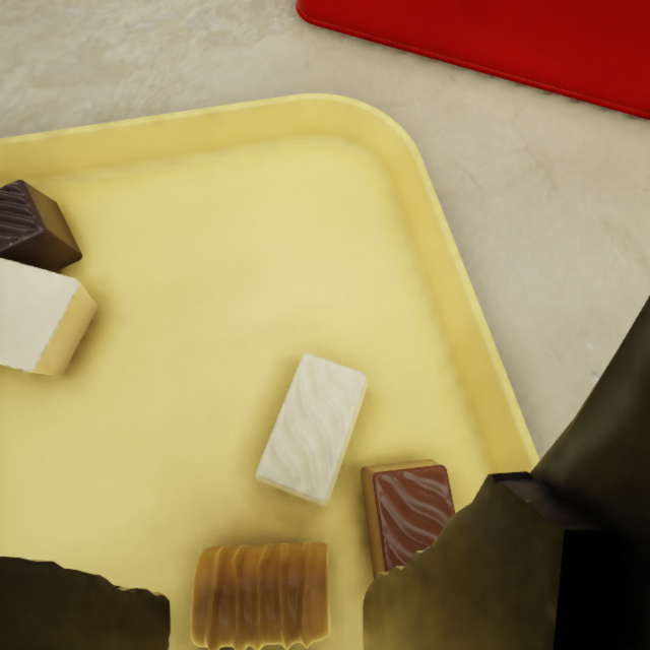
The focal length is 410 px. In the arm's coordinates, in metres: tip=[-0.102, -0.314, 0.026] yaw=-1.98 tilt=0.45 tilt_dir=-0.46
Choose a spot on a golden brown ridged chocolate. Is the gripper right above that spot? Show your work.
Golden brown ridged chocolate: pixel (272, 591)
Going straight down, the gripper lands at: (270, 556)
Error right in the picture ≈ 0.001 m
Error up in the picture ≈ -0.006 m
Picture right, in the arm's axes = (cos(yaw), sin(yaw)) = (cos(-1.98), sin(-1.98)) = (-0.398, -0.917)
Picture up, in the arm's axes = (-sin(yaw), cos(yaw)) = (0.917, -0.398)
Move = error right · picture right + error up · picture up = 0.001 · (-0.398, -0.917) + (-0.006) · (0.917, -0.398) = (-0.006, 0.001) m
Target = tip + move = (-0.102, -0.314) + (-0.006, 0.001) = (-0.108, -0.313) m
Length of the move = √((-0.006)² + 0.001²) = 0.006 m
Lined up (within 0.02 m)? 0.006 < 0.02, so yes
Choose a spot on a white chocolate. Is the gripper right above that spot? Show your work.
White chocolate: pixel (319, 394)
Going straight down, the gripper lands at: (270, 556)
Error right in the picture ≈ 0.012 m
Error up in the picture ≈ 0.038 m
Picture right, in the arm's axes = (cos(yaw), sin(yaw)) = (cos(-1.98), sin(-1.98)) = (-0.398, -0.917)
Picture up, in the arm's axes = (-sin(yaw), cos(yaw)) = (0.917, -0.398)
Move = error right · picture right + error up · picture up = 0.012 · (-0.398, -0.917) + 0.038 · (0.917, -0.398) = (0.030, -0.026) m
Target = tip + move = (-0.102, -0.314) + (0.030, -0.026) = (-0.072, -0.340) m
Length of the move = √(0.030² + (-0.026)²) = 0.040 m
Lined up (within 0.02 m)? 0.040 ≥ 0.02, so no
